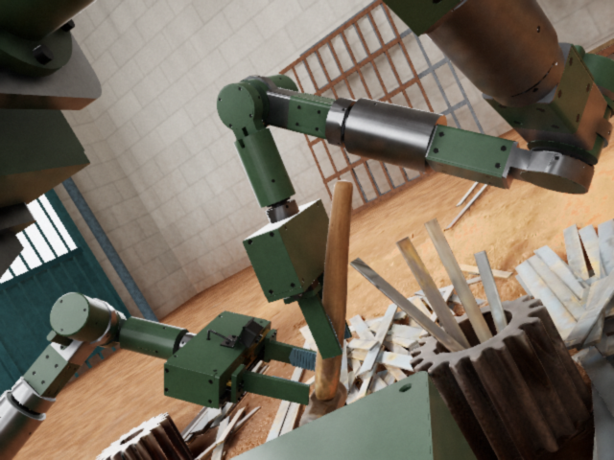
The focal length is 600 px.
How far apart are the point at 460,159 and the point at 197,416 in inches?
52.20

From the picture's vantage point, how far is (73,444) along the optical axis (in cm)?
225.9

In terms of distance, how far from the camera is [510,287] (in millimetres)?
1302

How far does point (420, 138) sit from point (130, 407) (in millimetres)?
2030

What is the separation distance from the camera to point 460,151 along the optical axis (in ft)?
1.841

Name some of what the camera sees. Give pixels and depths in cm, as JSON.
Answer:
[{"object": "grey metal bar", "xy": [485, 279], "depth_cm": 84.2}, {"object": "flat metal bar", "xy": [409, 247], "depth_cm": 88.6}, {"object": "hammer", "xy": [341, 267], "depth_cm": 65.2}, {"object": "long narrow bar", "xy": [411, 310], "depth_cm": 87.2}]

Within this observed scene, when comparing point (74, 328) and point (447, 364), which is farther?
point (447, 364)

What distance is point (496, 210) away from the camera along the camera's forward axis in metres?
1.851

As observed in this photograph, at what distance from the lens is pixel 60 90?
0.362 meters

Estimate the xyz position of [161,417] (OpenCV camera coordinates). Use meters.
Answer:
(-0.323, 0.417, 1.329)

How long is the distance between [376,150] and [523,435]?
16.08 inches

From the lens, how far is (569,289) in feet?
3.307

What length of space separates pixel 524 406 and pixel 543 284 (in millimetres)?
460

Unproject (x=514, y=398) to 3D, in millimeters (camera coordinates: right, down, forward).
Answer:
(258, 209, 742)

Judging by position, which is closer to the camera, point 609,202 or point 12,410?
point 12,410

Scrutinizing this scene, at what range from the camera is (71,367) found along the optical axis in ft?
2.441

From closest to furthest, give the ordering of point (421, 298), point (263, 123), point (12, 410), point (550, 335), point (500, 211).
point (263, 123), point (12, 410), point (550, 335), point (421, 298), point (500, 211)

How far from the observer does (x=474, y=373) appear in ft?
2.449
